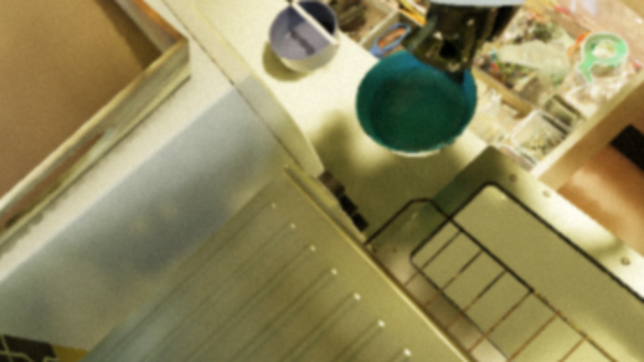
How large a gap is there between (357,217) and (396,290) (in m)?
0.191

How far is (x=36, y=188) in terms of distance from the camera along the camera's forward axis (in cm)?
56.8

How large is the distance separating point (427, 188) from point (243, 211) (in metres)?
0.310

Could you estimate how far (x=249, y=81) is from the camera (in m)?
0.569

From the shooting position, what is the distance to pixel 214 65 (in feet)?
1.873

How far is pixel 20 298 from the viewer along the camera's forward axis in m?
0.591

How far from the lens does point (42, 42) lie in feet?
2.125

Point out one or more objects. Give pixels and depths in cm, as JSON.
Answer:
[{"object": "teal bowl", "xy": [423, 119], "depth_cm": 62.3}]

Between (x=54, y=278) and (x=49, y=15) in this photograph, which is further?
(x=49, y=15)

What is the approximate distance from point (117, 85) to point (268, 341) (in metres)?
0.300

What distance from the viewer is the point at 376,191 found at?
808 millimetres

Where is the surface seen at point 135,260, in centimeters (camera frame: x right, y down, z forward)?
(-22.1, 9.2, 67.5)

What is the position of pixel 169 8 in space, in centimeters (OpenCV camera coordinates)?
(-17.1, -19.3, 61.9)

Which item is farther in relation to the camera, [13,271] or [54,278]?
[54,278]

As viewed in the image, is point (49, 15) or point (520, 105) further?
point (520, 105)

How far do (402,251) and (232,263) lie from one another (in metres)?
0.228

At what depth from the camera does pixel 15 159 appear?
59.1cm

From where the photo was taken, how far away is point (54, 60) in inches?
24.83
